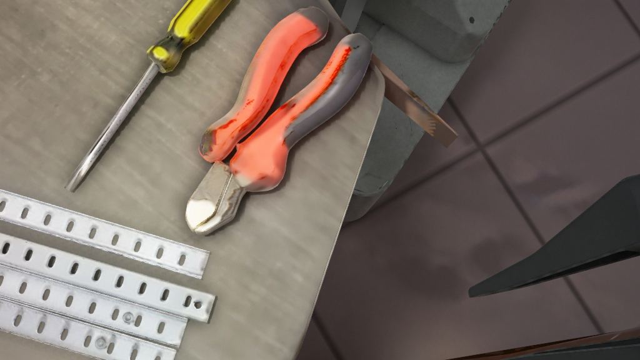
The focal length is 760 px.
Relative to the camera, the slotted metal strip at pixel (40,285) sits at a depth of 0.41 m.
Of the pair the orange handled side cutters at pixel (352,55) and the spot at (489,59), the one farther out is the spot at (489,59).
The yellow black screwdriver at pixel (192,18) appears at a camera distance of 0.45 m.
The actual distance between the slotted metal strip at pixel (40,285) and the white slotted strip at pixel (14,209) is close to 0.05 m.
